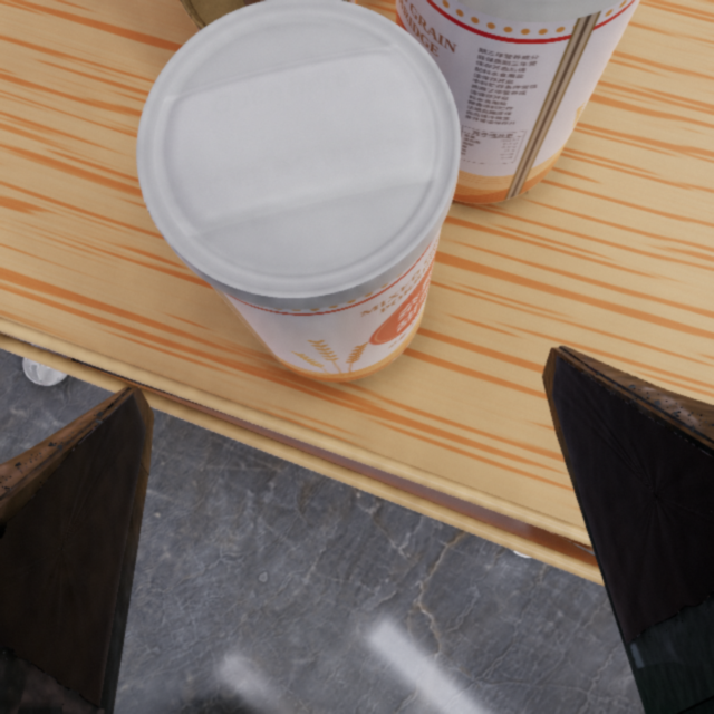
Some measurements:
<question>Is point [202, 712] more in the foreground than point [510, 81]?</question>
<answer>no</answer>
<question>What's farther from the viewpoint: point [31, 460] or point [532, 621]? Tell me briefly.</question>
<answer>Of point [31, 460] and point [532, 621], the one farther from the camera is point [532, 621].</answer>
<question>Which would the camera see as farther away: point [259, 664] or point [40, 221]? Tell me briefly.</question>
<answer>Between point [40, 221] and point [259, 664], the one that lies farther from the camera is point [259, 664].</answer>
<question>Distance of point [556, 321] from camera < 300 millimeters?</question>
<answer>yes</answer>
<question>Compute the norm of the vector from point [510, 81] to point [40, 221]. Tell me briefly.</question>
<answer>The straight-line distance between point [510, 81] and point [40, 221] is 186 millimeters.</answer>
